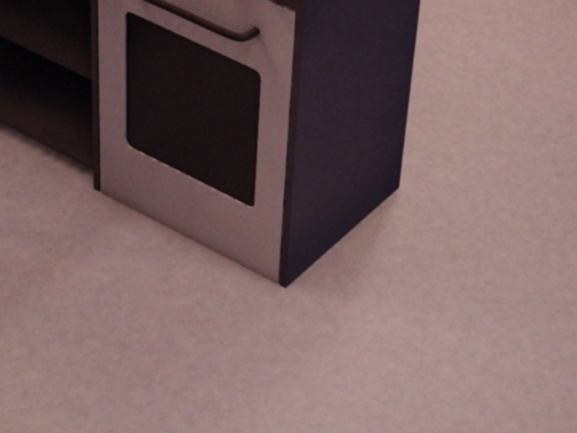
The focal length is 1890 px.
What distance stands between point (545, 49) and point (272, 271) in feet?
2.258

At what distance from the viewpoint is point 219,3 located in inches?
87.11

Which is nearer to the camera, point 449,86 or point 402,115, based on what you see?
point 402,115

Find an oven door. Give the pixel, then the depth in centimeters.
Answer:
(222, 150), 234.6 centimeters

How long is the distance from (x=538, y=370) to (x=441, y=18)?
0.771 m

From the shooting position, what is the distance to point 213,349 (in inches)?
90.93

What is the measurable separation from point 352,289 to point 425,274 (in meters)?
0.102

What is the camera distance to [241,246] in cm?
241.3

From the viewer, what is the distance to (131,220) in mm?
2490

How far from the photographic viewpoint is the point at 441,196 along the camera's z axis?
2564 mm

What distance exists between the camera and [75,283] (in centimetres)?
239.0

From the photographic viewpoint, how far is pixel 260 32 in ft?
7.208

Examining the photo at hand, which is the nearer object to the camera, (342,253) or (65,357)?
(65,357)

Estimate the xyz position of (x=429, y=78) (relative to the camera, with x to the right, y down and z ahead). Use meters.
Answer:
(0.207, -0.203, 2.778)

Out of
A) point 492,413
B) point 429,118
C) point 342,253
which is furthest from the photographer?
point 429,118

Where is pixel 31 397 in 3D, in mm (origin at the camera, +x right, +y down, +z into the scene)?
(-303, 213, 2231)

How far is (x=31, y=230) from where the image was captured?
2465 mm

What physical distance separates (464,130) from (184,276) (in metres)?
0.509
